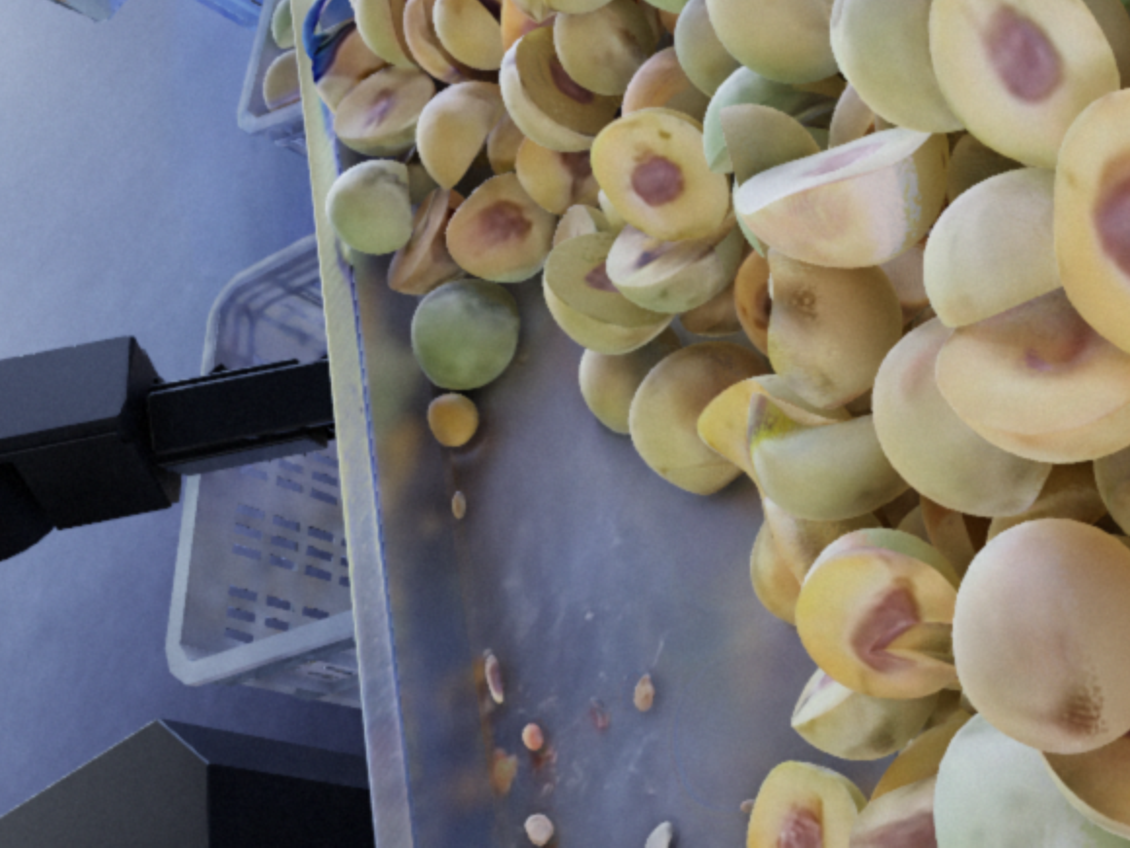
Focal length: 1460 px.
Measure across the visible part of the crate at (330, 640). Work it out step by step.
Physical size ≈ 17.7 cm
Edge pixels: (244, 473), (265, 690)
Size in the image = √((265 − 244)² + (690 − 473)²) = 218 px
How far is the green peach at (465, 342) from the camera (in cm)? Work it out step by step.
Physical size ≈ 6.4 cm
Edge pixels: (465, 278), (465, 389)
Size in the image = 389 − 278 = 111 px
Depth = focal length × physical size ÷ size in the image = 1460 × 6.4 ÷ 111 = 84.2 cm
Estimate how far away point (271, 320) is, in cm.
128.5
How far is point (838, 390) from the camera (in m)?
0.51
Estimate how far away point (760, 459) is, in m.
0.52
